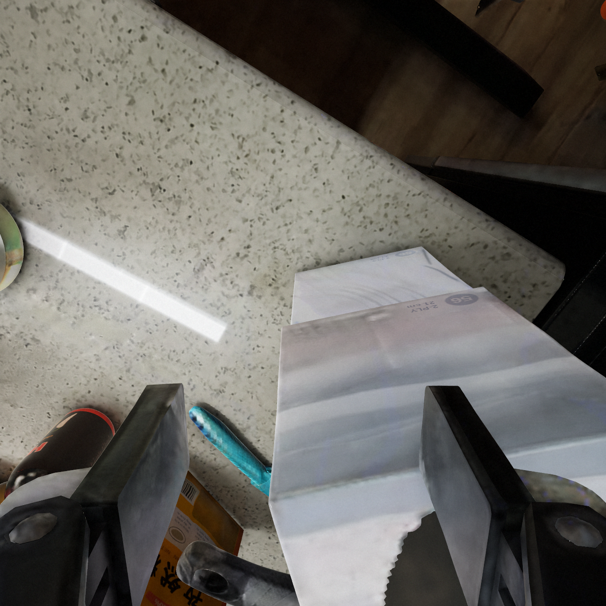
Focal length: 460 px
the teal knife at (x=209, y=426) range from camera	40.2 cm
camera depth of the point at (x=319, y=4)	105.5 cm
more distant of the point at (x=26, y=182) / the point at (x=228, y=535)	the point at (x=228, y=535)
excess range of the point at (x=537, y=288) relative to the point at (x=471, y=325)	17.7 cm
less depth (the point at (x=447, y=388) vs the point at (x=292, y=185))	the point at (x=447, y=388)
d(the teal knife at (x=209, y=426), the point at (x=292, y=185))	21.9 cm
